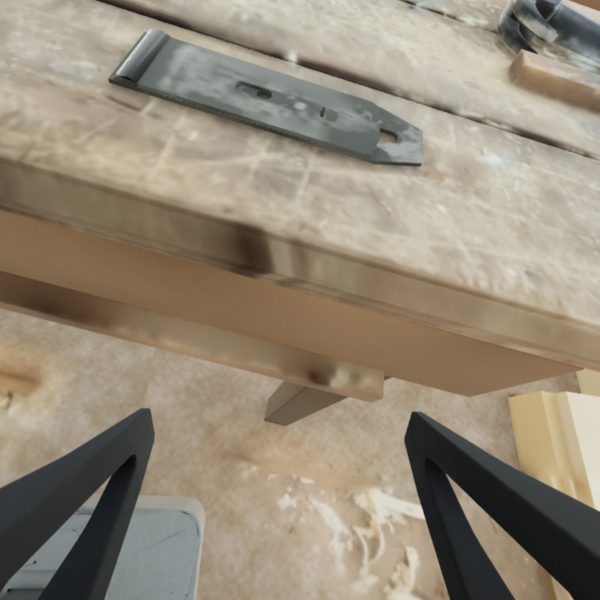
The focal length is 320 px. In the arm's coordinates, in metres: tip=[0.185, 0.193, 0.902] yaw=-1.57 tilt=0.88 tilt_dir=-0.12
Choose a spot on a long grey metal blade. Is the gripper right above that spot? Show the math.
Long grey metal blade: at (230, 88)
Spot straight below the gripper: (225, 453)
Error right in the picture ≈ -0.031 m
Error up in the picture ≈ 0.179 m
Picture right, in the arm's axes = (cos(yaw), sin(yaw)) = (cos(-1.57), sin(-1.57)) = (0.001, -1.000)
Picture up, in the arm's axes = (-sin(yaw), cos(yaw)) = (1.000, 0.001)
Move = error right × picture right + error up × picture up = -0.031 × (0.001, -1.000) + 0.179 × (1.000, 0.001) = (0.179, 0.031) m
Goal = tip + move = (0.185, 0.193) + (0.179, 0.031) = (0.364, 0.224) m
Distance to move = √(0.179² + 0.031²) = 0.182 m
Lined up (within 0.02 m)? 0.182 ≥ 0.02, so no
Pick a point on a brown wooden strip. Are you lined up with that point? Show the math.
Brown wooden strip: at (522, 66)
Spot straight below the gripper: (225, 453)
Error right in the picture ≈ 0.180 m
Error up in the picture ≈ 0.263 m
Picture right, in the arm's axes = (cos(yaw), sin(yaw)) = (cos(-1.57), sin(-1.57)) = (0.001, -1.000)
Picture up, in the arm's axes = (-sin(yaw), cos(yaw)) = (1.000, 0.001)
Move = error right × picture right + error up × picture up = 0.180 × (0.001, -1.000) + 0.263 × (1.000, 0.001) = (0.263, -0.180) m
Goal = tip + move = (0.185, 0.193) + (0.263, -0.180) = (0.448, 0.013) m
Distance to move = √(0.263² + (-0.180)²) = 0.319 m
Lined up (within 0.02 m)? 0.319 ≥ 0.02, so no
